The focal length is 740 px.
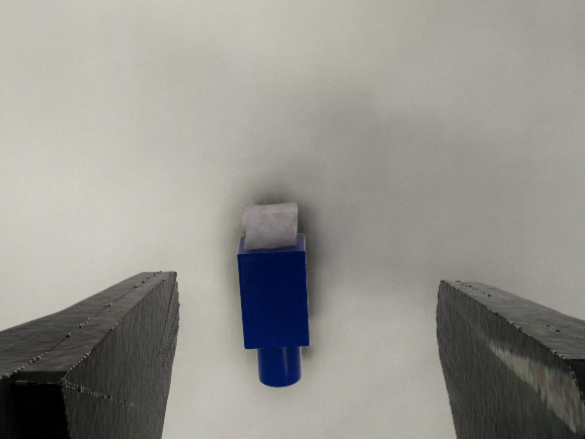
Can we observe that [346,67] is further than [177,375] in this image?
No

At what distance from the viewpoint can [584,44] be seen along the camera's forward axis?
15.0 centimetres

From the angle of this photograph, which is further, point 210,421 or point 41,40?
point 210,421

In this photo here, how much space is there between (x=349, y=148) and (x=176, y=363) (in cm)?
6.4

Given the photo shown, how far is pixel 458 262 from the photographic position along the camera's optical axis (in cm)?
16.4

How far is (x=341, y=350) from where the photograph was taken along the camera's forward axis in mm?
171

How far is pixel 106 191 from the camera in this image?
0.16 metres

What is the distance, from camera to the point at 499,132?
155mm

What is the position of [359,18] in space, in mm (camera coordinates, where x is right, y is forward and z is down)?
(13, 148, -40)

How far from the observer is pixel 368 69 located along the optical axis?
0.496 ft

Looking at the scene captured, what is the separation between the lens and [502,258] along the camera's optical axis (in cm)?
16.4

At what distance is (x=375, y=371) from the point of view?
0.566 feet

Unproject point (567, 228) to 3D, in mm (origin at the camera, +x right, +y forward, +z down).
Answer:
(60, 162, 2)

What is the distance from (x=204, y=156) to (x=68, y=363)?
9.3 centimetres

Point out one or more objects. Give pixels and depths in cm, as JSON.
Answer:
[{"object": "blue pen cap", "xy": [265, 234], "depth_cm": 15.2}]

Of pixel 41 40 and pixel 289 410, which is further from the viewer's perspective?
pixel 289 410

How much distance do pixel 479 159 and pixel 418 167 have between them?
0.043ft

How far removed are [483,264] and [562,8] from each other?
5.6cm
